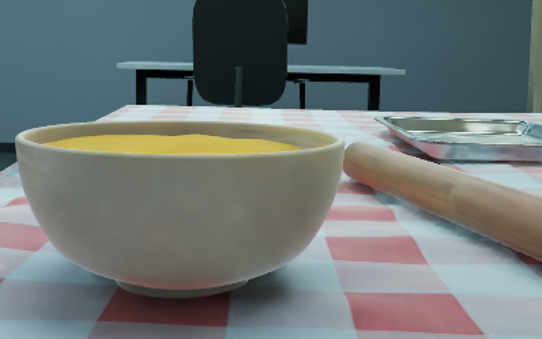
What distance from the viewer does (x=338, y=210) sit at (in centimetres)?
42.3

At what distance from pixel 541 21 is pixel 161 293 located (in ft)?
3.892

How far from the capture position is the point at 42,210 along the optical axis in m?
0.252

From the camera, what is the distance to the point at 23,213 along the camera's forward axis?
381 millimetres

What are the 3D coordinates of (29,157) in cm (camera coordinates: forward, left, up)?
(25.0, 7.6, 0.4)

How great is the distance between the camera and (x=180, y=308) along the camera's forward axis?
25.9 centimetres

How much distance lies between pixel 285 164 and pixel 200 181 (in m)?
0.027

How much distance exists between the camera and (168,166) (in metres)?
0.229

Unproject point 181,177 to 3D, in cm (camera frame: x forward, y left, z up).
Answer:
(22.9, 2.6, -0.2)

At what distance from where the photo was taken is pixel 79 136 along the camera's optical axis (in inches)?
12.47

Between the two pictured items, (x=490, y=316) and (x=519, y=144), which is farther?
(x=519, y=144)

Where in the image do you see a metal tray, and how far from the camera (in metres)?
(450,146), 0.624 metres

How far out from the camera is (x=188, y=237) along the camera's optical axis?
0.237m

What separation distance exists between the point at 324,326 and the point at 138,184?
74 millimetres

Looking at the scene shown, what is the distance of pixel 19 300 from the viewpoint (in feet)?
0.862

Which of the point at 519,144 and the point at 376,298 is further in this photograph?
the point at 519,144

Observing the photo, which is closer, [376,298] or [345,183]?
[376,298]

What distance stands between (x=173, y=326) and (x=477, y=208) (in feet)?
0.565
